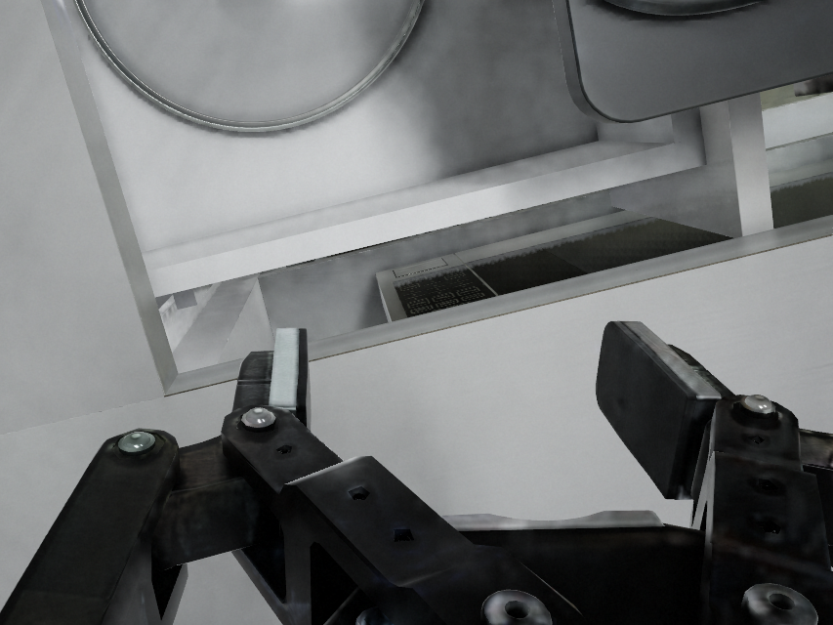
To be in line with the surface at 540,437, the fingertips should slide 8.6 cm right.
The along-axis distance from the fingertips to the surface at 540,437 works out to 16.8 cm.
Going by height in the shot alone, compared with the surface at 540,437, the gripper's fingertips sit higher.
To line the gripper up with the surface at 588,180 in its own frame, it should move 12.7 cm right and 1.9 cm down.
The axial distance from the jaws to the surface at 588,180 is 25.7 cm.
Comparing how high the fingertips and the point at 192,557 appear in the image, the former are higher.
